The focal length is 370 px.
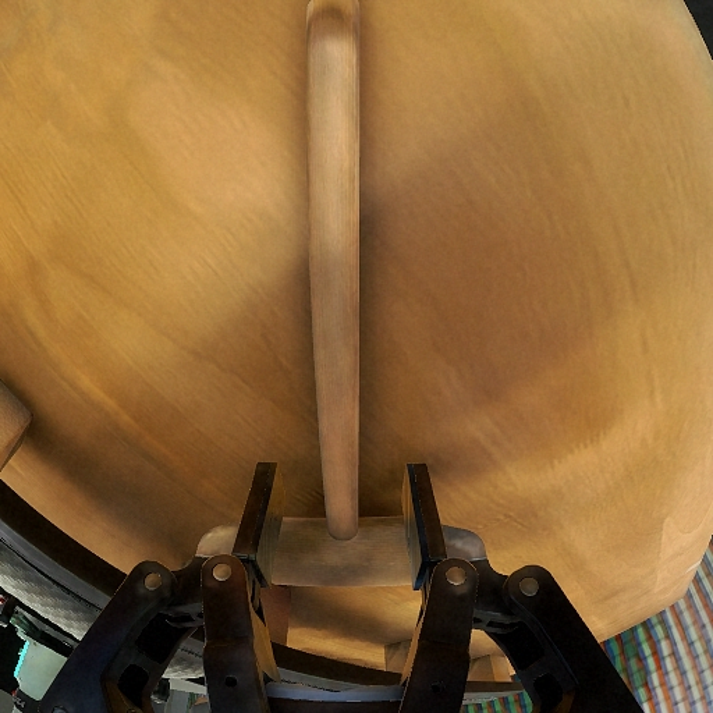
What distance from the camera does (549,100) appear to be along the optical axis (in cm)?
6.7

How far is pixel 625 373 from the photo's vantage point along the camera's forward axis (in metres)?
0.109

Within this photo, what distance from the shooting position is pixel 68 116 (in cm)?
6.5

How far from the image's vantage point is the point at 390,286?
9.4 centimetres

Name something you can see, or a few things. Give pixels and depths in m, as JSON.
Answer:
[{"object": "wooden mallet", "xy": [346, 543], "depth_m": 0.121}]

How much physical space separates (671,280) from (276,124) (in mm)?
130

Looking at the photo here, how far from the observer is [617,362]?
0.106 meters

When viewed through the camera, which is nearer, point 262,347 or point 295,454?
point 262,347

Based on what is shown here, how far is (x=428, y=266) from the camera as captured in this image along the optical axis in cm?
9.2

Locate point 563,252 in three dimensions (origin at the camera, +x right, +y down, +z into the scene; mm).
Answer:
(58, -29, 88)

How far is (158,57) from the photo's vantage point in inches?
2.39

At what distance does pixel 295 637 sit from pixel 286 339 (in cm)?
29.3

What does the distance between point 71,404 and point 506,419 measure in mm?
169

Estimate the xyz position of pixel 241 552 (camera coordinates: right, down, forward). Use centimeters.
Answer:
(-3.0, 5.2, 8.4)

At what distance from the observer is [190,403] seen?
11.5 centimetres

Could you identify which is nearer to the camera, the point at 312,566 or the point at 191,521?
the point at 312,566

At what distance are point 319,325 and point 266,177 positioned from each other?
3.9 cm

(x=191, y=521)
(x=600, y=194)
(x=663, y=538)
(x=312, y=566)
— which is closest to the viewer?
(x=600, y=194)
